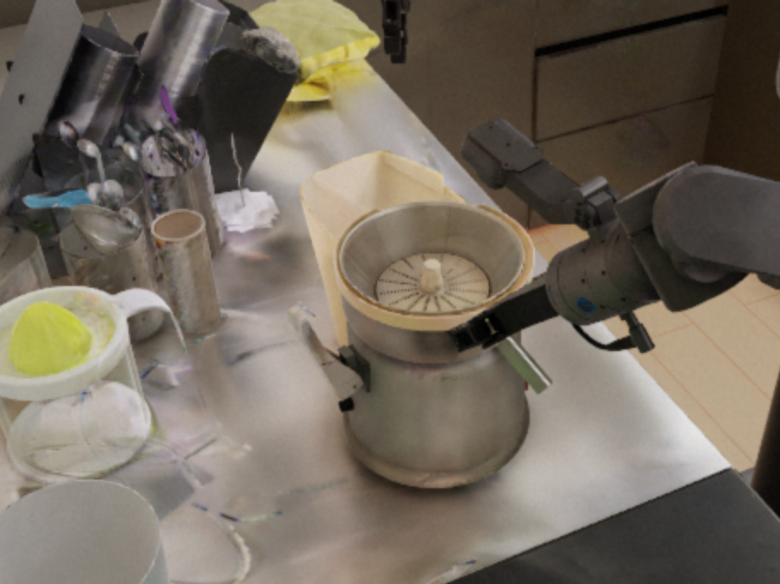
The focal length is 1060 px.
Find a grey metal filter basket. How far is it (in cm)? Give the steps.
Pixel: (412, 238)
Opposite edges: (339, 257), (524, 257)
Apparent size = 524 - 339 = 185 px
Actual size ~ 18.2 cm
Distance from the camera = focal length * actual size / apparent size = 1060 * 18.2 / 185 = 104.3 cm
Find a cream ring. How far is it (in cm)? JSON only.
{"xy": [367, 305], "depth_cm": 98.5}
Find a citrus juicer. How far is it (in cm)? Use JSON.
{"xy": [57, 329], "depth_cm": 106.9}
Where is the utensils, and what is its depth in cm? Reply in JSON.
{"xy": [180, 131], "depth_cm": 139.8}
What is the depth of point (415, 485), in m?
1.113
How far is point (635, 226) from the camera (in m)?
0.647
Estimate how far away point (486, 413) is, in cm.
107.8
